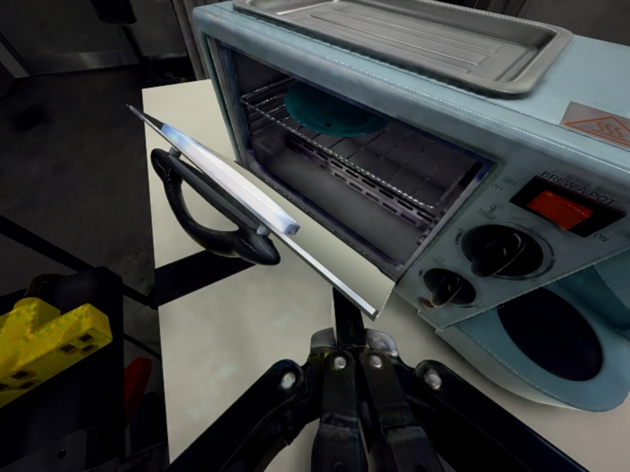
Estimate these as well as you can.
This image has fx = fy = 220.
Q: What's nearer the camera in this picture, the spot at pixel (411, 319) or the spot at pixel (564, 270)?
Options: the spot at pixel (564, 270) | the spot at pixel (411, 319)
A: the spot at pixel (564, 270)
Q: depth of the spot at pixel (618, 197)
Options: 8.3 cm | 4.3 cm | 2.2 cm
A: 8.3 cm
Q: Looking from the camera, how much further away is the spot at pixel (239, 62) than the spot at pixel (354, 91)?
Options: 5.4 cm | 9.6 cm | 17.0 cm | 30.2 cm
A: 9.6 cm
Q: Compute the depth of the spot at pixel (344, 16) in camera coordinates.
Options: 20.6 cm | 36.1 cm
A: 20.6 cm
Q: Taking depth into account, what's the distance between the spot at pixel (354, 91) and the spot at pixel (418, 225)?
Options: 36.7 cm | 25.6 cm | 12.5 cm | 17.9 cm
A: 17.9 cm
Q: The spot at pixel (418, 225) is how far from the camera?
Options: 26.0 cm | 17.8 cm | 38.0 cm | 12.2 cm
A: 26.0 cm
